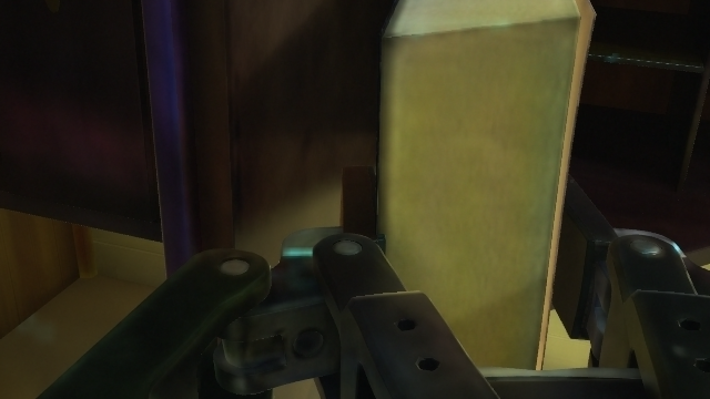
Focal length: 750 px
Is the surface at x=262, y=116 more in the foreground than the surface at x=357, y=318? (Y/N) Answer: N
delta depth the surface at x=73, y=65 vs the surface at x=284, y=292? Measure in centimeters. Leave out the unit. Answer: 46.7
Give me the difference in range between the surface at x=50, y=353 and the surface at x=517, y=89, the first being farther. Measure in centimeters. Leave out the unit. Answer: 108.1
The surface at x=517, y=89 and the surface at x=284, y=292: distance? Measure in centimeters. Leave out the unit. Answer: 4.9
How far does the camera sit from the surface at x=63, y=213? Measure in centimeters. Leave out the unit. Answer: 66.5
